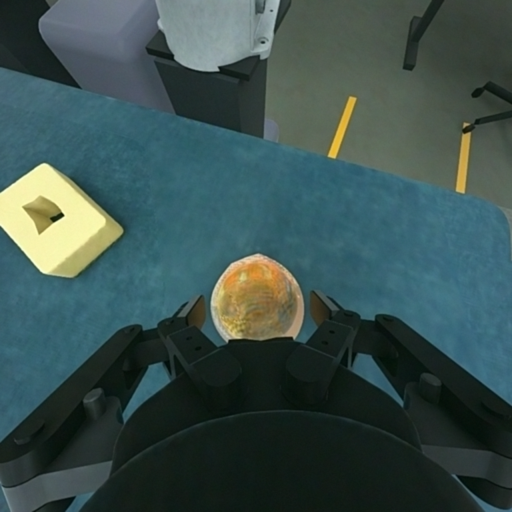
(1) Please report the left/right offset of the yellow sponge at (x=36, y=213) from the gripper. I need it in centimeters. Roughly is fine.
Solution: 23 centimeters to the left.
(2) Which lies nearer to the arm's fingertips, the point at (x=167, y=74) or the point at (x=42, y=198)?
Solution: The point at (x=42, y=198).
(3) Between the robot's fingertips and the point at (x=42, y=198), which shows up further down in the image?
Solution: The robot's fingertips.
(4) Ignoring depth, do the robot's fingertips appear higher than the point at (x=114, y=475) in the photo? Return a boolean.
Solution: True.
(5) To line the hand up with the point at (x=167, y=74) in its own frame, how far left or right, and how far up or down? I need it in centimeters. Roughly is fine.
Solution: 14 centimeters to the left / 30 centimeters up.
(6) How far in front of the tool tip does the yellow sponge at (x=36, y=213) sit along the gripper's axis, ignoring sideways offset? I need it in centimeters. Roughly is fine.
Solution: 5 centimeters.
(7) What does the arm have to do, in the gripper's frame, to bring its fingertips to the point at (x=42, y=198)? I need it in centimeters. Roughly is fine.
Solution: 22 centimeters to the left / 9 centimeters up / 5 centimeters forward.
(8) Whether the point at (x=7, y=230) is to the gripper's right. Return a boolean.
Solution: False
